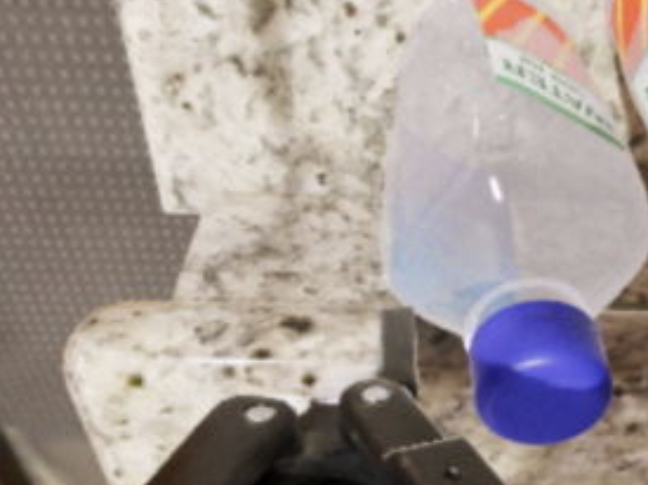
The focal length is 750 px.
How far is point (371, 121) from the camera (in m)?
0.31
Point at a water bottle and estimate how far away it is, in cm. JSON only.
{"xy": [521, 215], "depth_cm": 17.7}
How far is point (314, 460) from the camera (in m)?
0.12
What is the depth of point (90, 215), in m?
1.36
